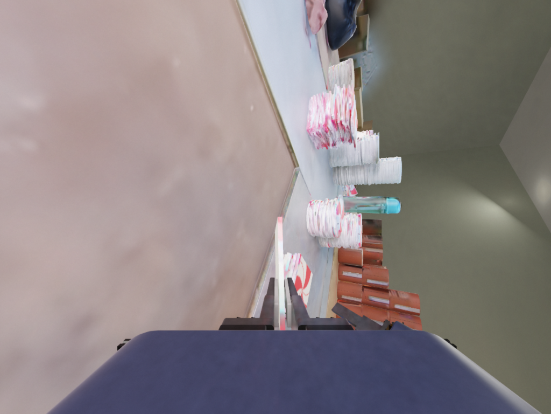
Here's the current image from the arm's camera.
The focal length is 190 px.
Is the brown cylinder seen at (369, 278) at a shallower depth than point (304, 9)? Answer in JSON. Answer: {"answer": false}
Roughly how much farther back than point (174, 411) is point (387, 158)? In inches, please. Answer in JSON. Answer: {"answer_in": 26.4}
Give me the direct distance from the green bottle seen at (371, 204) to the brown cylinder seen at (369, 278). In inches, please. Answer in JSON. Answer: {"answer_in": 12.4}
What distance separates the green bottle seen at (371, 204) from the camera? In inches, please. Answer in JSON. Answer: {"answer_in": 31.3}
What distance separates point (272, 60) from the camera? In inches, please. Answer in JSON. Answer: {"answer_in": 13.2}
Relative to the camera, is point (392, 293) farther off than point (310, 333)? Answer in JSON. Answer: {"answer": true}
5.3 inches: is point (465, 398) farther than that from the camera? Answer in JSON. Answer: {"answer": false}
